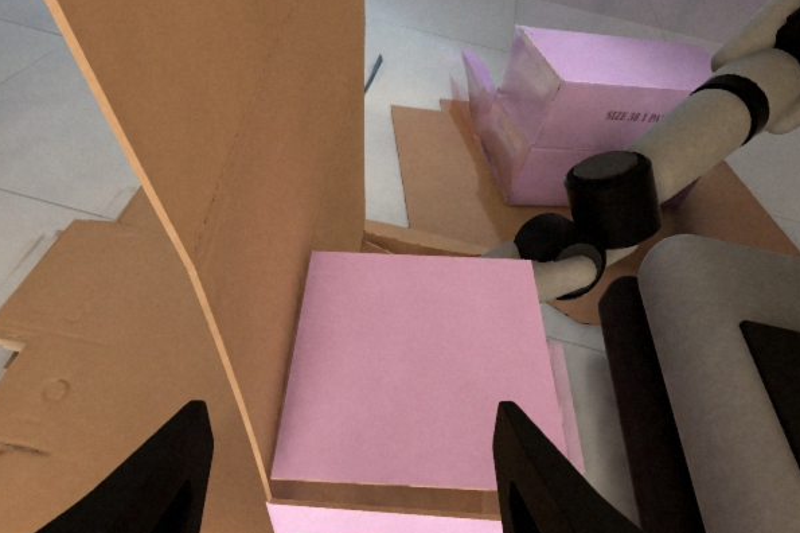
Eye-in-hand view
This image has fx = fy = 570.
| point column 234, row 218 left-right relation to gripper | left |
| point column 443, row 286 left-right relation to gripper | right |
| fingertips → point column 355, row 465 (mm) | 78 |
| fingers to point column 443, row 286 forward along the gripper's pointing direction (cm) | 11.3 |
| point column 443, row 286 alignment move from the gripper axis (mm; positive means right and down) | 34, 46 |
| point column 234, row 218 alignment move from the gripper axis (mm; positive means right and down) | -32, -22 |
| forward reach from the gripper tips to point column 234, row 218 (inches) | 1.9 |
